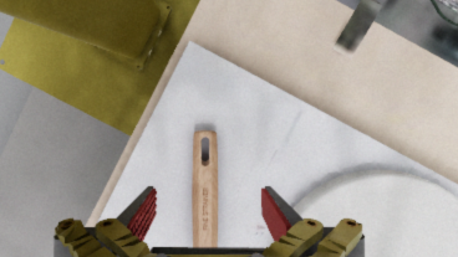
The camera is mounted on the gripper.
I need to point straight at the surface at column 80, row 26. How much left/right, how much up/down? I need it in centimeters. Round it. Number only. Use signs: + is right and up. [-17, +18]
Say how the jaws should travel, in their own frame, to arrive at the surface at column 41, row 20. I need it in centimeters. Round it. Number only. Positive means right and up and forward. [-18, +17, +4]
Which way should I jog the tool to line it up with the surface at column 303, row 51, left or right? right
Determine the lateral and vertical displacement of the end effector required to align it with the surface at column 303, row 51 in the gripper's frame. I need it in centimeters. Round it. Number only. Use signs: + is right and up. [+9, +13]
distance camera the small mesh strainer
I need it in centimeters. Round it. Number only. 19
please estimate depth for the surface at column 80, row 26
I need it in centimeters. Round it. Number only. 29
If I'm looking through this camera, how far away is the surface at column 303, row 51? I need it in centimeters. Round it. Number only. 22
